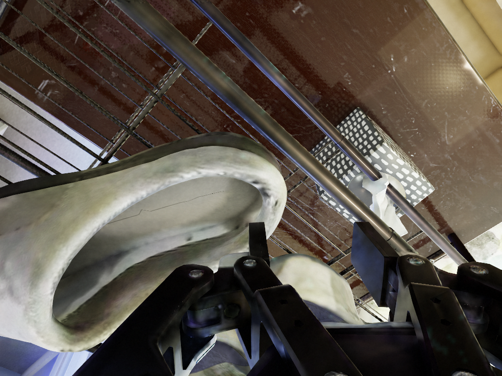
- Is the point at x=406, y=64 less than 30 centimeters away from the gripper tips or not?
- no
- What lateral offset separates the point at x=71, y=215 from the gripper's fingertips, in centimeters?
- left 12.3 centimeters
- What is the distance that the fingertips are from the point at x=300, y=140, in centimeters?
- 42.1 centimeters
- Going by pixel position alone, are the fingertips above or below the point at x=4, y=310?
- above
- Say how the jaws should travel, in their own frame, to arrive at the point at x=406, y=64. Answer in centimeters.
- right 20.7 centimeters, up 9.6 centimeters, forward 38.0 centimeters
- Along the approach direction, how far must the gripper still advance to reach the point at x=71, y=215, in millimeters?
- 25 millimeters
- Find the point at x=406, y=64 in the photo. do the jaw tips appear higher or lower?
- lower
